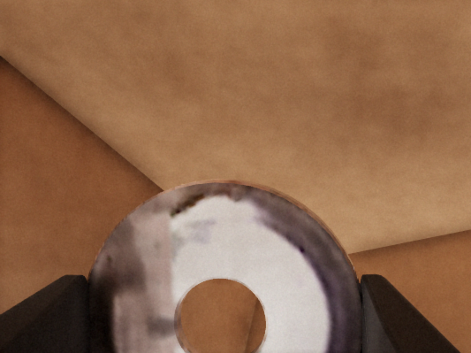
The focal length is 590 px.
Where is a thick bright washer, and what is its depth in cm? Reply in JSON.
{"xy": [146, 269], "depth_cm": 8.3}
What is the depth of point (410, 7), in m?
0.103
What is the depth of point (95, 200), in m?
0.143
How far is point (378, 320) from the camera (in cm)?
6.7
